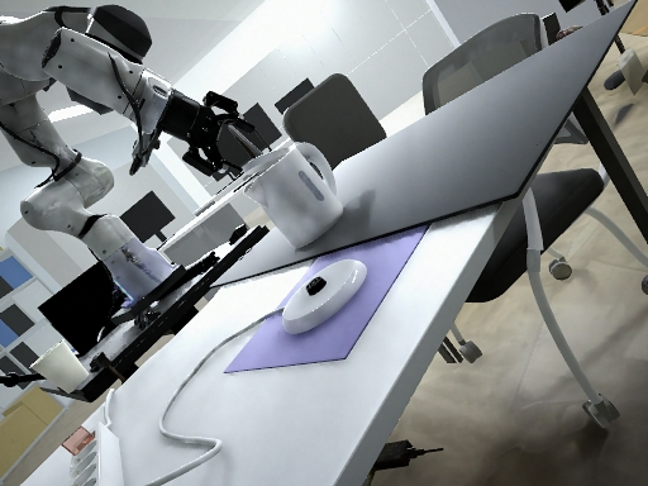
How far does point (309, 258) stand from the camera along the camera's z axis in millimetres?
832

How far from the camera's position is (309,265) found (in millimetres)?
831

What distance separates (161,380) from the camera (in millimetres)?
836

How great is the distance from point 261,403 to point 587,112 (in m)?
0.746

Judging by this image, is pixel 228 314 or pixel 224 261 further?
pixel 224 261

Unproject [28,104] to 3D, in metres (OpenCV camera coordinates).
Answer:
(-0.697, -0.327, 1.121)

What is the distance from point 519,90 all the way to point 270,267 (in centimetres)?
56.6

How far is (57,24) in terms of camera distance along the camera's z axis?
2.865 feet

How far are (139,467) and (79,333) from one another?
1338 mm

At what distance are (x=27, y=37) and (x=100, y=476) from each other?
789 mm

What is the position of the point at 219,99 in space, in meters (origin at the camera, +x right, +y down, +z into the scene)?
(-0.190, -0.261, 0.863)

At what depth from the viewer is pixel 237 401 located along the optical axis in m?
0.556

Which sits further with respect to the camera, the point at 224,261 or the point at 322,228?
the point at 224,261

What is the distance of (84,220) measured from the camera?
48.56 inches

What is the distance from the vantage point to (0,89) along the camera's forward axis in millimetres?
1013

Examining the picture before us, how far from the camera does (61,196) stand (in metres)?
1.207

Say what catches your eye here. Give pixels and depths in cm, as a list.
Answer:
- kettle power cord (162, 480): 40.7 cm
- black board (527, 110): 71.3 cm
- white kettle (301, 190): 87.7 cm
- white paper cup (57, 366): 110.3 cm
- white power strip (99, 463): 55.6 cm
- purple mat (376, 253): 65.5 cm

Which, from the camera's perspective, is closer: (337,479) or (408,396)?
(337,479)
